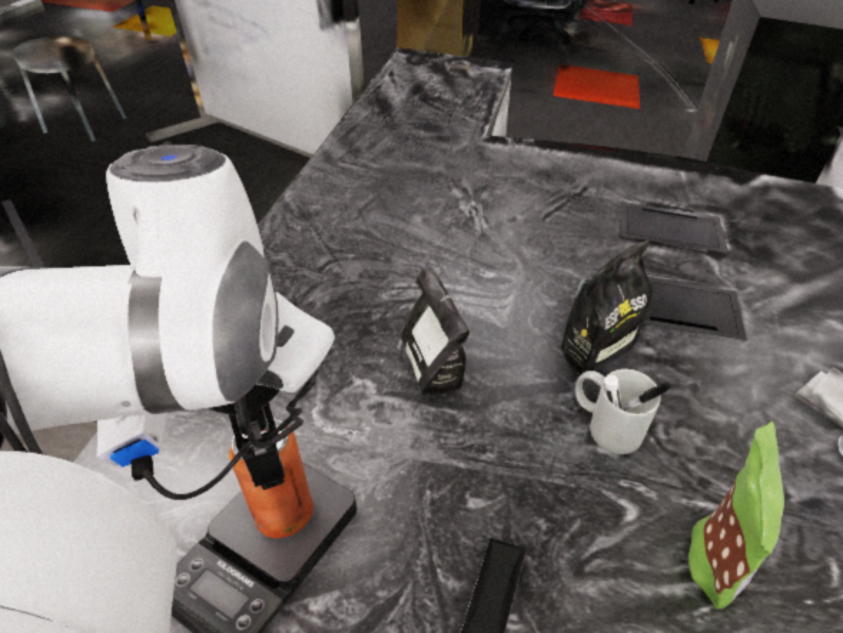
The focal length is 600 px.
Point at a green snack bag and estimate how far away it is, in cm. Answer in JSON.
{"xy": [727, 537], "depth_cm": 67.7}
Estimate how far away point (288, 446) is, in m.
0.615
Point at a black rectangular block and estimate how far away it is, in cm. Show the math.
Location: (485, 609)
Endpoints: (472, 591), (512, 602)
Apparent size = √((512 - 472)² + (602 - 591)²) = 41 px
Actual size ≈ 4.6 cm
Distance from the camera = focal length · actual size / apparent size = 600 · 4.6 / 41 = 67.3 cm
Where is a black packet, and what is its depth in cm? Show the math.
Location: (438, 322)
Endpoints: (419, 296), (456, 389)
Apparent size = √((456 - 419)² + (389 - 296)²) = 100 px
Actual size ≈ 15.4 cm
Distance from the camera = focal length · actual size / apparent size = 600 · 15.4 / 100 = 92.4 cm
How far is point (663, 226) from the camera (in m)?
1.293
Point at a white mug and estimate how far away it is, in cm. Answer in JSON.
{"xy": [629, 433], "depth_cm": 82.0}
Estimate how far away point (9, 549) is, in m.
0.153
